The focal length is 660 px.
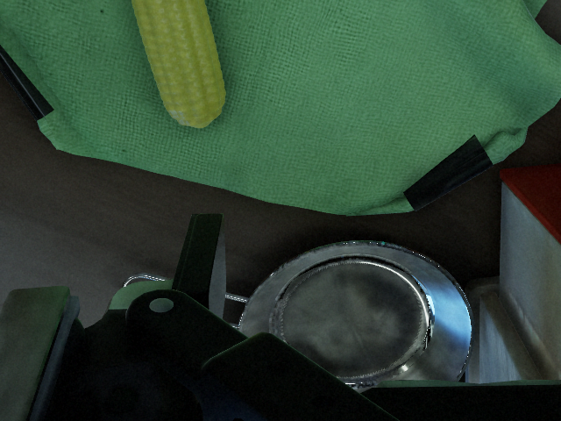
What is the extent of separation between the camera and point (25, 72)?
0.327 meters

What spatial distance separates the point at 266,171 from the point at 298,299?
0.087 meters

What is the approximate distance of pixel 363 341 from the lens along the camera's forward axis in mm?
411

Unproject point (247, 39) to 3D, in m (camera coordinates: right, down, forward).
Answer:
(-0.016, -0.083, 0.324)

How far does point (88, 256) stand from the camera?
15.05 inches

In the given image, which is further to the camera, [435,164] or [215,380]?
[435,164]

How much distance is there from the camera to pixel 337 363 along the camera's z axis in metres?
0.419

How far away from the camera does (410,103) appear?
34.1cm

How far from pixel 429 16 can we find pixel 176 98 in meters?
0.127

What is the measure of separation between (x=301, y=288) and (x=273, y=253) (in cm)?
2.9

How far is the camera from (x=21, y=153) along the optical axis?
0.353m

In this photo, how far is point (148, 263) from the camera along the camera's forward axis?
15.15 inches

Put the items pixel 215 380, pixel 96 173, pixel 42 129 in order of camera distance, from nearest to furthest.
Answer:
pixel 215 380, pixel 42 129, pixel 96 173

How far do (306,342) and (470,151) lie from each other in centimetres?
15.3

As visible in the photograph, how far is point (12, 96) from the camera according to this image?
33.9 centimetres

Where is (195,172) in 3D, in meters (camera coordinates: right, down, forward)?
(-0.045, -0.020, 0.357)

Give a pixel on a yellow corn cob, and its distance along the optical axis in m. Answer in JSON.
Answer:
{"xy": [184, 67], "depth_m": 0.299}

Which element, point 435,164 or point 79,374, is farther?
point 435,164
